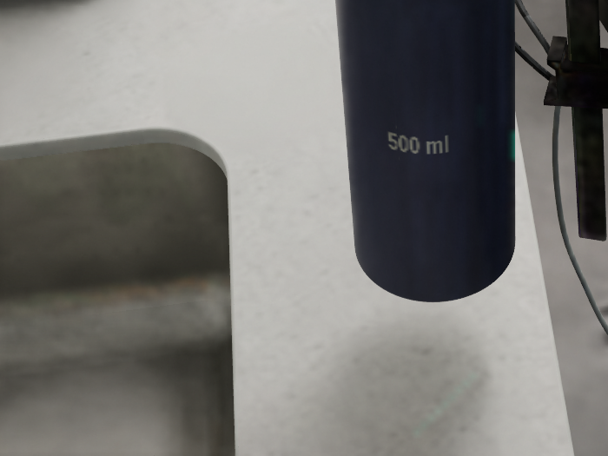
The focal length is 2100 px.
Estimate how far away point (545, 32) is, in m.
2.444
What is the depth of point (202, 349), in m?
1.183
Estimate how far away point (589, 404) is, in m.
2.051
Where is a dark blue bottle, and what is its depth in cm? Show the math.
Pixel: (432, 23)
Endpoints: (343, 99), (515, 92)
Span in pixels = sqrt((515 - 343)^2 + (99 - 92)^2) = 172 px
Real span ≈ 7.1 cm
Distance = focal length * real span / span in pixels = 2100 * 7.1 / 172 = 86.7 cm
